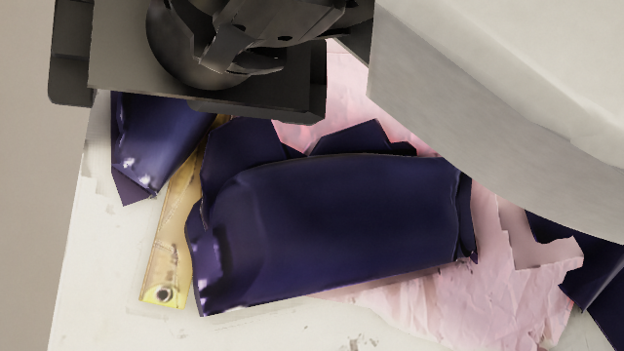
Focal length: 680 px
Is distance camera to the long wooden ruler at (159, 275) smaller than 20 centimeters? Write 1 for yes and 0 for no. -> 0
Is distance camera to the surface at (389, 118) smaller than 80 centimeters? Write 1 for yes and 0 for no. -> 1
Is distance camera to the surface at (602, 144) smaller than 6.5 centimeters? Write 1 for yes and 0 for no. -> 0
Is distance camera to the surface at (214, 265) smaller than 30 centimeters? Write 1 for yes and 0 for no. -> 0
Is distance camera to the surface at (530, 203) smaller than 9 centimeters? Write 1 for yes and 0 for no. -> 0
